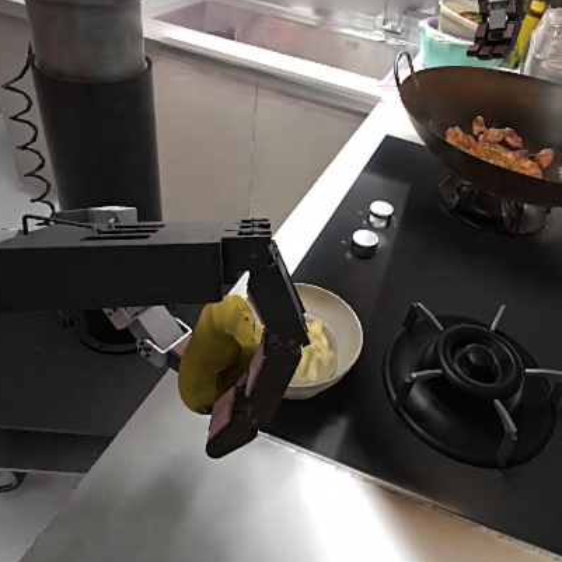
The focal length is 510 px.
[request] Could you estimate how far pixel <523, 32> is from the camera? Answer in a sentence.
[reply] It's about 1.41 m away.
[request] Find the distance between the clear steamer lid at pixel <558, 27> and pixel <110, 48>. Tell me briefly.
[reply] Somewhere around 0.87 m.
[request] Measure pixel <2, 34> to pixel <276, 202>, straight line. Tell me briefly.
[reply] Estimated: 1.02 m.
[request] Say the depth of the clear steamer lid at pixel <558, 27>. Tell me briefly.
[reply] Close to 0.93 m.
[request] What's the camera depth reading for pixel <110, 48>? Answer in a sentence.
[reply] Its depth is about 0.71 m.
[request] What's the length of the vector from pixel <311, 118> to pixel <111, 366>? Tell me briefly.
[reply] Around 0.81 m, point to point.
